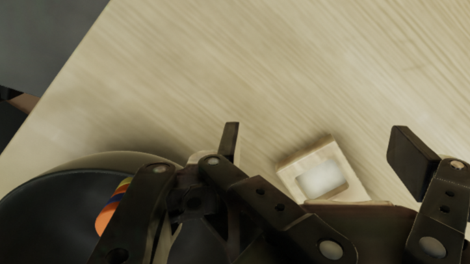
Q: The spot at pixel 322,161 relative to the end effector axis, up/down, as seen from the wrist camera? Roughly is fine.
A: Move 5 centimetres down.
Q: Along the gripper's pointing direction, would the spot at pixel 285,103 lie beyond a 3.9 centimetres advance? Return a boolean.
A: true
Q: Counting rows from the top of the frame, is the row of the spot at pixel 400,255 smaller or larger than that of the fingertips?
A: The row number is larger for the spot at pixel 400,255.
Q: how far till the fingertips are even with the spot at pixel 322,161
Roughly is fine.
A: Approx. 5 centimetres.
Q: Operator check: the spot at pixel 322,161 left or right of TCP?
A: Hmm, right.
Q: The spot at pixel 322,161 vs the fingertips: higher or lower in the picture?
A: In the picture, the spot at pixel 322,161 appears lower than the fingertips.
